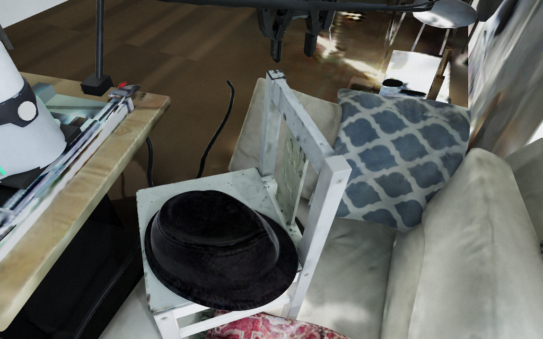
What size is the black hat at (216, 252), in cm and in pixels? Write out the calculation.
Real span ≈ 25.4 cm
Edges: (152, 216), (285, 290)
Span in the image = √((285 − 152)² + (290 − 216)²) = 152 px
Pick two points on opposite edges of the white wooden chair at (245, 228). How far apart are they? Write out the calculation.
Real span ≈ 37.9 cm
Edges: (152, 315), (331, 148)
Span in the image = √((331 − 152)² + (315 − 148)²) = 245 px
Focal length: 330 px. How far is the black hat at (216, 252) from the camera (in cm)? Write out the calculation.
Distance = focal length × real span ÷ span in the image = 330 × 25.4 ÷ 152 = 55.1 cm
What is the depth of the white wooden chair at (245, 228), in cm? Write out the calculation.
Distance = focal length × real span ÷ span in the image = 330 × 37.9 ÷ 245 = 51.0 cm
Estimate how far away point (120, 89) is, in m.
0.828
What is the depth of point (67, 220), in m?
0.622
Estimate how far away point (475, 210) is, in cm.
67.5
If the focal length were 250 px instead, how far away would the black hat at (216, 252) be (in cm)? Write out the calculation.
Distance = focal length × real span ÷ span in the image = 250 × 25.4 ÷ 152 = 41.8 cm
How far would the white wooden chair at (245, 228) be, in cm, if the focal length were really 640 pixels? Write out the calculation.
Distance = focal length × real span ÷ span in the image = 640 × 37.9 ÷ 245 = 99.0 cm
